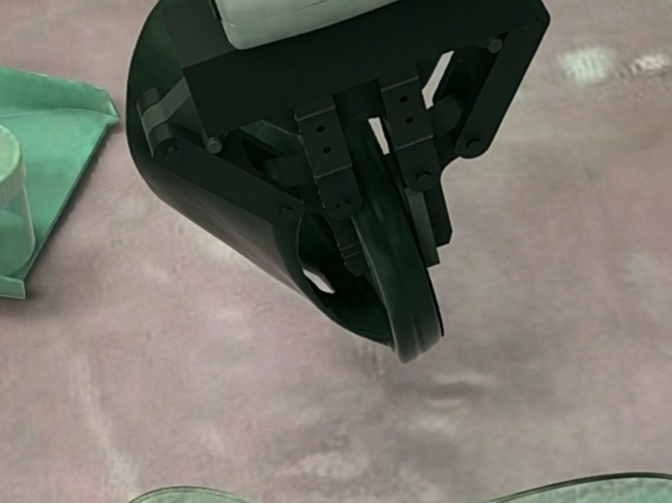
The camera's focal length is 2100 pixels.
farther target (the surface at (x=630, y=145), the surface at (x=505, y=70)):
The surface at (x=630, y=145).
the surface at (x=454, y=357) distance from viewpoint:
0.85m.
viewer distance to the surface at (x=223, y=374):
0.85m.
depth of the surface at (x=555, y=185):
0.93m.
